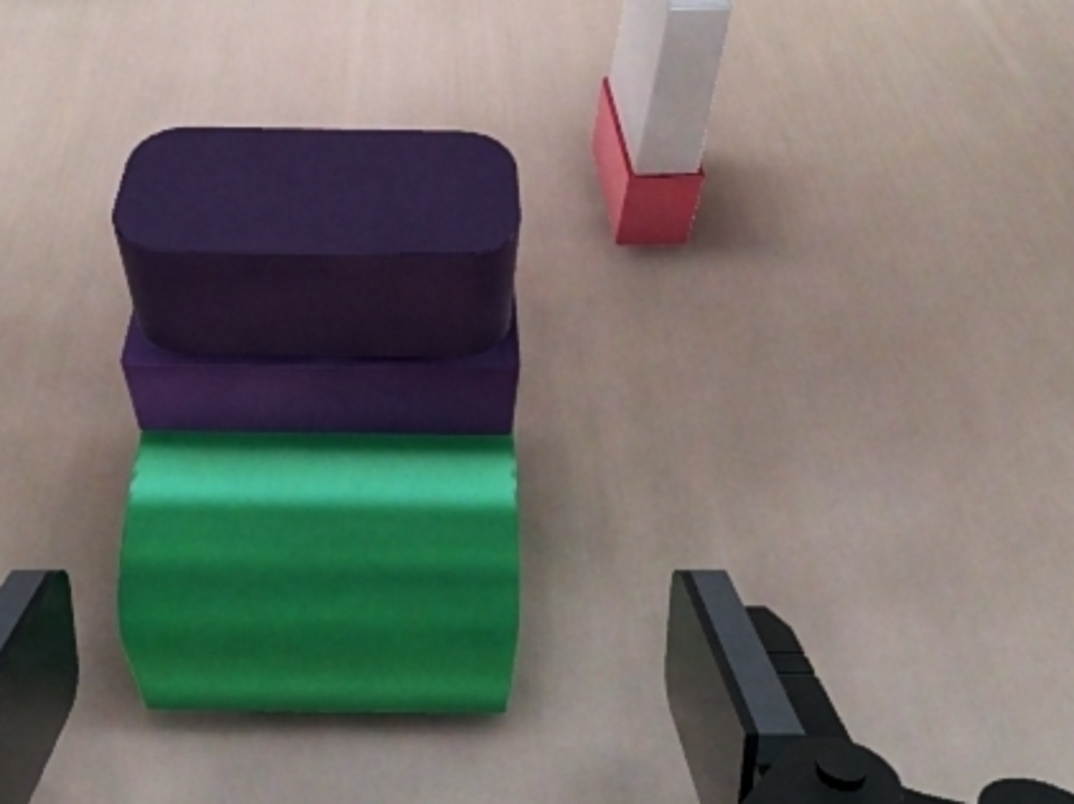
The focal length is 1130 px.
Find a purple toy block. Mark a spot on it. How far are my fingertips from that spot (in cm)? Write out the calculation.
Where the fingertips would meet: at (373, 601), depth ≈ 16.8 cm
Purple toy block: at (418, 273), depth ≈ 16.2 cm
Ahead = object depth - fingertip depth = 16.2 - 16.8 = -0.6 cm
Right of the fingertips ≈ 0.7 cm
Down from the fingertips ≈ -4.9 cm
Total distance = √(ahead² + right² + down²) = √((-0.6)² + 0.7² + (-4.9)²) = 5.0 cm
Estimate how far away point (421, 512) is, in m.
0.179
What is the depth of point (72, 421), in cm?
23.6
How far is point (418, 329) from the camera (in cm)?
17.1
